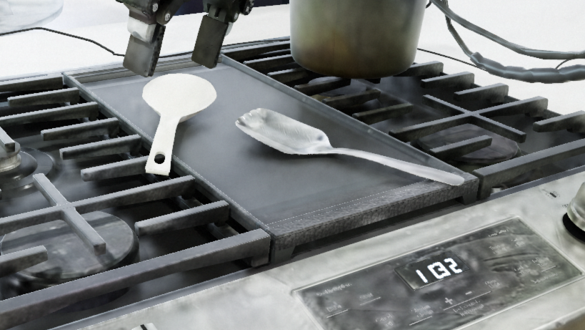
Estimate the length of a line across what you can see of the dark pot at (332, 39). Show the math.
Actual size ≈ 17.1 cm
Edges: (290, 18), (423, 18)
Size in the image = 423 - 290 = 133 px
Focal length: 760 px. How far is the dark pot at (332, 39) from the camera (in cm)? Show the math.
Depth = focal length · actual size / size in the image = 760 · 17.1 / 133 = 97.7 cm
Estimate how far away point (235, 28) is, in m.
1.388
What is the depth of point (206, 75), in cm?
100.8
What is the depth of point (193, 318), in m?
0.539
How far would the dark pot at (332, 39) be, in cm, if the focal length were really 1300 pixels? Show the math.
Depth = focal length · actual size / size in the image = 1300 · 17.1 / 133 = 167.1 cm
